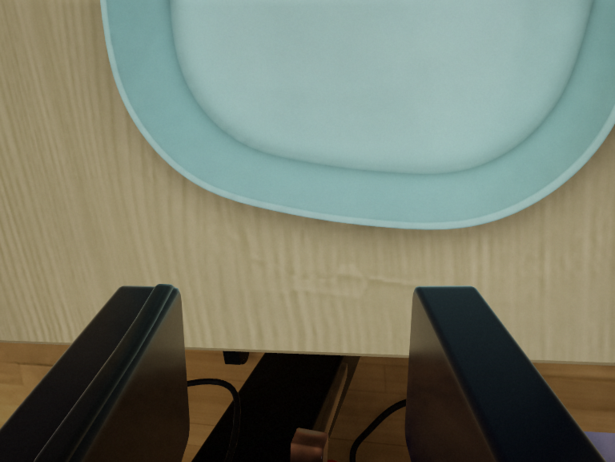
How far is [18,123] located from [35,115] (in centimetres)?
1.1

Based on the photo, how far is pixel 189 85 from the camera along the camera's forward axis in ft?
0.807

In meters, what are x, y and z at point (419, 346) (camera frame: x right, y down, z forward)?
(0.013, 0.013, 0.066)

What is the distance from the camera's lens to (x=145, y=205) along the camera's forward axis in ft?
0.904

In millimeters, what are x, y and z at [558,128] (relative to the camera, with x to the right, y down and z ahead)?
(86, -35, 203)

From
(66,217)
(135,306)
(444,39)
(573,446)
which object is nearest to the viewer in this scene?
(573,446)

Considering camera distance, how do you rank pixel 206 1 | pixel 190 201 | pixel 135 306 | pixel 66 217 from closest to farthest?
pixel 135 306 < pixel 206 1 < pixel 190 201 < pixel 66 217

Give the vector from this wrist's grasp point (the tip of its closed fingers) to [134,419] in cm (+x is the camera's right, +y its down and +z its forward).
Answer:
(-1.4, 0.1, -2.3)

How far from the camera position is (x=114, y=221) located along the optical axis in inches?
11.15

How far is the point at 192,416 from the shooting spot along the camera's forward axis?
4.094ft

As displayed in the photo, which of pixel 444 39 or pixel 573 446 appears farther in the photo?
pixel 444 39

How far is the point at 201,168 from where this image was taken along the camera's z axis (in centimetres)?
23.2

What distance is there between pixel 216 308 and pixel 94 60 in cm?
12.5

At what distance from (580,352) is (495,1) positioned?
0.141 metres

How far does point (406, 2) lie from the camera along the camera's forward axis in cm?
21.2

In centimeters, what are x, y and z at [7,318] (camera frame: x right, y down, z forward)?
(-16.5, 4.8, 32.3)

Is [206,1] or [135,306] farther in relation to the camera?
[206,1]

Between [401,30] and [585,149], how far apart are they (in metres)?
0.077

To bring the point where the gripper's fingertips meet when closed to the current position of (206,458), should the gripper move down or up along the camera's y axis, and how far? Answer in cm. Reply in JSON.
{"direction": "down", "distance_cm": 19.2}

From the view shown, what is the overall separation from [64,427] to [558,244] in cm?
22.0

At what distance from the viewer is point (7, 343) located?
1.327 metres

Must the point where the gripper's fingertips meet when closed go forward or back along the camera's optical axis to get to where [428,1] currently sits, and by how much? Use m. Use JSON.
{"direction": "forward", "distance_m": 0.136}

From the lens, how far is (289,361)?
69.1 centimetres

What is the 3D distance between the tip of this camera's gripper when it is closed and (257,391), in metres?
0.587

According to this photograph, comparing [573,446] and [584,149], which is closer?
[573,446]

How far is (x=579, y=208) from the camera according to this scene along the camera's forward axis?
22.2 cm

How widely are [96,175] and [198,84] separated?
72mm
